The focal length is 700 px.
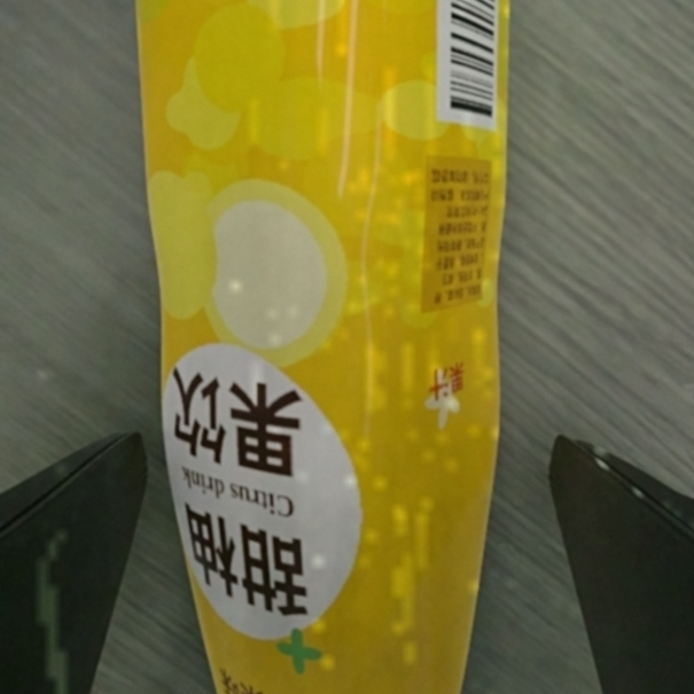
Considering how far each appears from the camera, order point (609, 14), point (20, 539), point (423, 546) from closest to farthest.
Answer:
point (20, 539)
point (423, 546)
point (609, 14)

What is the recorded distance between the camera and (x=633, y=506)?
0.11 m

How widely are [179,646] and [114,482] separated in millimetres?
78

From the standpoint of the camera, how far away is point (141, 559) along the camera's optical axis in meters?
0.18

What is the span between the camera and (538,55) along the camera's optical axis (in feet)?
0.51

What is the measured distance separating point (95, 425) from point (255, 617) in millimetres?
77

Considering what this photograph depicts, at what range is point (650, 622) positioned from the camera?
103 millimetres

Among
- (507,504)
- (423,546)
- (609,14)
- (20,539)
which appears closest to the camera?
(20,539)

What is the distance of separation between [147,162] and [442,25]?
5.5 cm

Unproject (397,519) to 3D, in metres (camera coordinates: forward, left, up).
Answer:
(0.112, -0.008, -0.027)

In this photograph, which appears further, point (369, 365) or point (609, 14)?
point (609, 14)

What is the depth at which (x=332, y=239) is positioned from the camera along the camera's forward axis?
0.10 m

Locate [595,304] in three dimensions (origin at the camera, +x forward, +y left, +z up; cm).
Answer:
(16.6, -5.9, 1.0)

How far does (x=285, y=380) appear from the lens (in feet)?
0.36

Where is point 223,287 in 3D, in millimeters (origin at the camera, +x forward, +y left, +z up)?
(112, 20, 10)

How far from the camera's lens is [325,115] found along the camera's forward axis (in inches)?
3.85

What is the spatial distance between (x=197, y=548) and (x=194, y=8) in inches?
3.60

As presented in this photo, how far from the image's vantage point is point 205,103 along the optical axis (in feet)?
0.35

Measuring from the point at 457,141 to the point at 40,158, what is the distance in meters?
0.11

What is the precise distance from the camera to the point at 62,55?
0.530ft

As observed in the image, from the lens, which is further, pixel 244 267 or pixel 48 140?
pixel 48 140

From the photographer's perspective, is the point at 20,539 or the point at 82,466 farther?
the point at 82,466

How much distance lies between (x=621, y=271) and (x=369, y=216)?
0.288 feet
